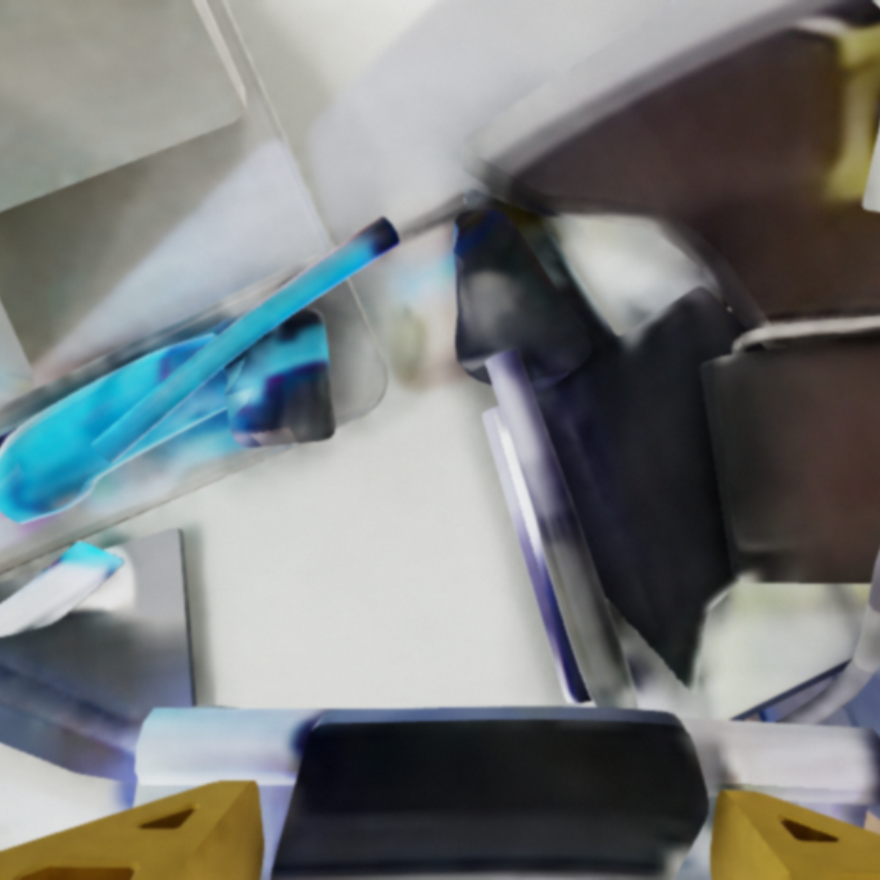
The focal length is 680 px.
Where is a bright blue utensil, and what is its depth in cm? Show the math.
Pixel: (77, 446)
Edge pixels: (178, 343), (221, 412)
Apparent size = sqrt((221 - 178)^2 + (412 - 343)^2) = 81 px
Real size ≈ 1.9 cm
Distance = focal length * real size / apparent size = 680 * 1.9 / 81 = 16.0 cm
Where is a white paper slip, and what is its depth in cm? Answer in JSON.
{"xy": [46, 596], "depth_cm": 17.0}
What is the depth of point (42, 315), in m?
0.177
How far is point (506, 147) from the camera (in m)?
0.176
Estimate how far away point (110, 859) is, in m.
0.066
